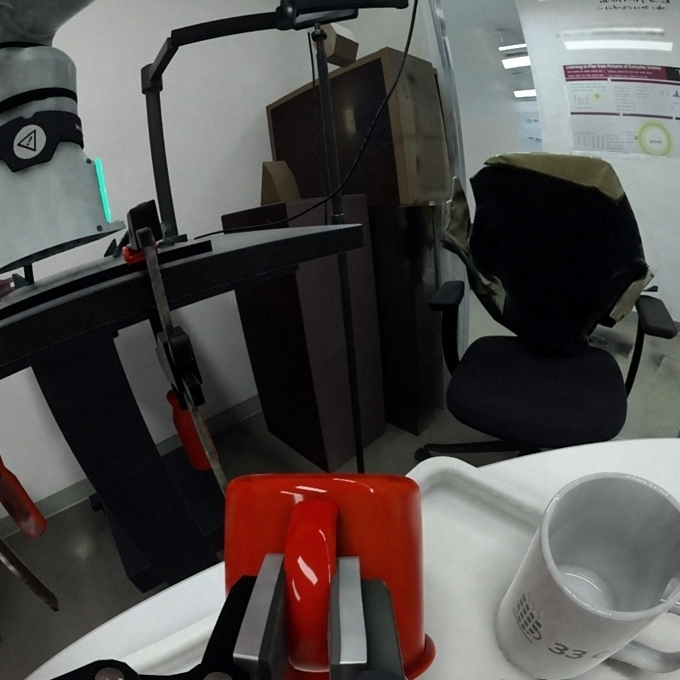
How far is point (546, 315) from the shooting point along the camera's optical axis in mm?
944

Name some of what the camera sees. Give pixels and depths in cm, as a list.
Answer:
- office chair (548, 402): 74.1 cm
- white mug (589, 581): 14.4 cm

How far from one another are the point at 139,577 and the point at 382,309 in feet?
3.922

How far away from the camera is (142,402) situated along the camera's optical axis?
1305 millimetres

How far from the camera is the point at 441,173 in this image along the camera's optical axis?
1100 mm

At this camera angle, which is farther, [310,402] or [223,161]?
[223,161]

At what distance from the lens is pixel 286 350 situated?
115.9 cm

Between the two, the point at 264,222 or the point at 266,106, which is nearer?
the point at 264,222

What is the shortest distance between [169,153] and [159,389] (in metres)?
0.988

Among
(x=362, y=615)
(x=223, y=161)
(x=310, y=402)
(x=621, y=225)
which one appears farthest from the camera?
(x=223, y=161)

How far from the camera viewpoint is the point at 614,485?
0.421 feet

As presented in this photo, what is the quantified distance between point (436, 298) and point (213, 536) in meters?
0.887

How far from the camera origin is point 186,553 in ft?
1.115

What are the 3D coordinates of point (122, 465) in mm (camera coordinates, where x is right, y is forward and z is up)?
(-209, 276, -120)

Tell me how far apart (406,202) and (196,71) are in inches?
43.00

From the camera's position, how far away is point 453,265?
1366mm

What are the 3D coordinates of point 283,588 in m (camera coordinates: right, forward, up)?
(-0.013, 0.063, -0.055)

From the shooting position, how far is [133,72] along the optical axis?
0.926m
